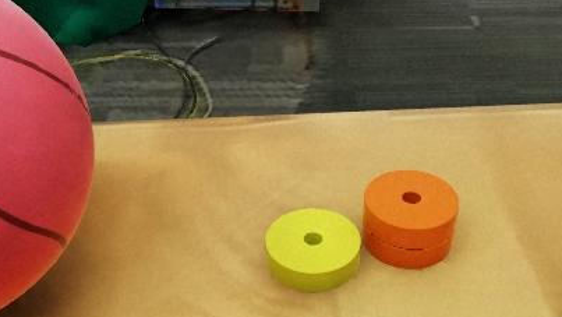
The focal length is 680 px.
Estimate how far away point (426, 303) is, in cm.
24.7
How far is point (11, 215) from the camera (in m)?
0.188
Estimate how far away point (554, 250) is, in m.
0.269
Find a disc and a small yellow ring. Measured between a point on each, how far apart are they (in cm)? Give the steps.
Disc: pixel (393, 217), depth ≈ 25.2 cm
Small yellow ring: pixel (306, 245), depth ≈ 25.5 cm
Gap across the image ≈ 3.4 cm
Depth gap = 25.5 − 25.2 = 0.3 cm
Straight-line distance = √(gap across the image² + depth gap²) = √(3.4² + 0.3²) = 3.4 cm
